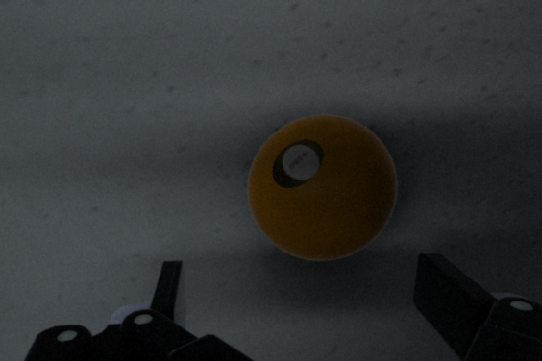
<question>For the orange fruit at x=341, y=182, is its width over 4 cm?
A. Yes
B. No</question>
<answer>A</answer>
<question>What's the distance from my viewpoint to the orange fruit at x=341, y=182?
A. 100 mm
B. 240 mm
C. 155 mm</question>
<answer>C</answer>
